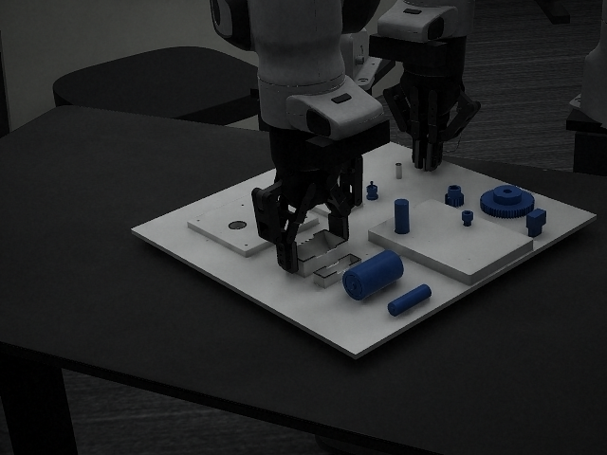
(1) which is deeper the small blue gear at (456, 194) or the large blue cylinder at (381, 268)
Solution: The small blue gear.
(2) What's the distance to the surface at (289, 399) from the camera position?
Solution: 1.00 m.
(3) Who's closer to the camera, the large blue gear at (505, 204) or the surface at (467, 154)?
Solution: The large blue gear at (505, 204).
